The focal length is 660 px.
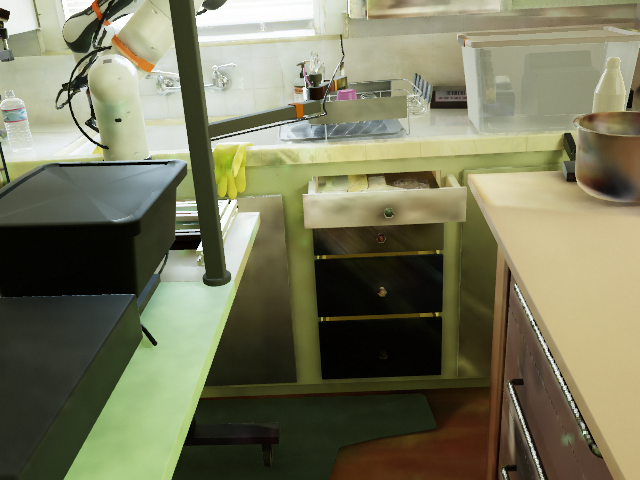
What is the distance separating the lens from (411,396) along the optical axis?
2314 mm

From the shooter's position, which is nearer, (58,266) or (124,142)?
(58,266)

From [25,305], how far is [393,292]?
1.234 metres

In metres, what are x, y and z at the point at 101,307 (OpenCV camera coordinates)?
(-0.364, 0.113, 1.101)

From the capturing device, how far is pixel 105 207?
1222 millimetres

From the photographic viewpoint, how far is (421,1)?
1.998 meters

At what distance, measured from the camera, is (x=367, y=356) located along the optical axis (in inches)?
86.86

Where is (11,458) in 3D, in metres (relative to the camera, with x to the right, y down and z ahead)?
(-0.354, 0.251, 0.758)

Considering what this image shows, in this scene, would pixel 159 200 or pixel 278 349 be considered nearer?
pixel 159 200

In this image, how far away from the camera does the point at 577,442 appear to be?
102.5cm

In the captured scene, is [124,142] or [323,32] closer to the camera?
[124,142]

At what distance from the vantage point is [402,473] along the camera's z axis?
1.975m

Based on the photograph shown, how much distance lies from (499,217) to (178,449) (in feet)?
2.472

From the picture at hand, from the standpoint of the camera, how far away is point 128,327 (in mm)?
1101

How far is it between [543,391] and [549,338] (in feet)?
1.183

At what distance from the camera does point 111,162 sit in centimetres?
150.0

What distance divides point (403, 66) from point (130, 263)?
1.521m
